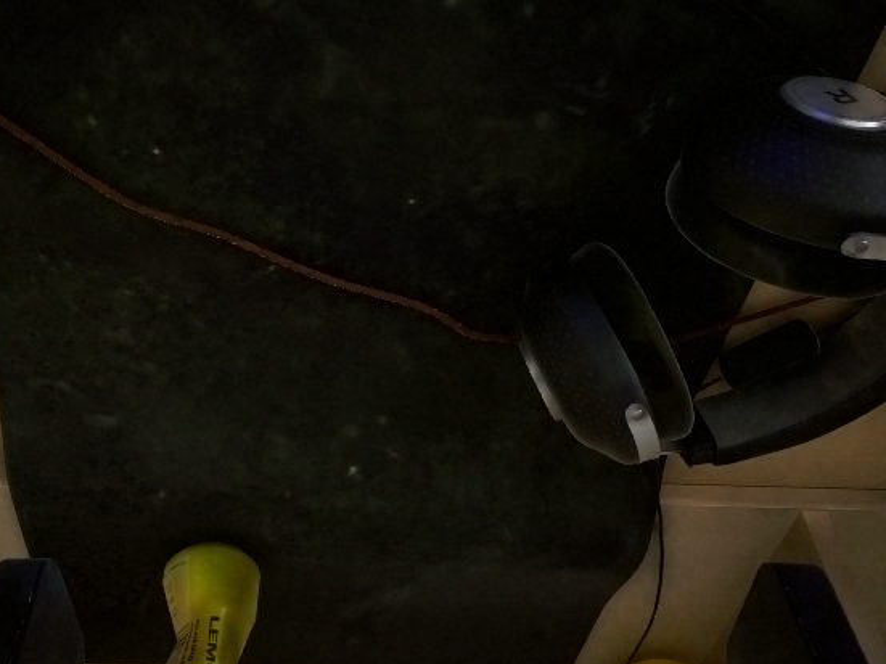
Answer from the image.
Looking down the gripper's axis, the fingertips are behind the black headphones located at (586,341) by 0.235 m.
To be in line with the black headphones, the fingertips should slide 0.089 m to the right.
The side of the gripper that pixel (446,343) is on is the right.
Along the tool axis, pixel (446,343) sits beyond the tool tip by 0.318 m.
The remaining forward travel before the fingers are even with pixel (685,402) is 0.224 m.
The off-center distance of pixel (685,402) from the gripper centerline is 0.135 m to the right.
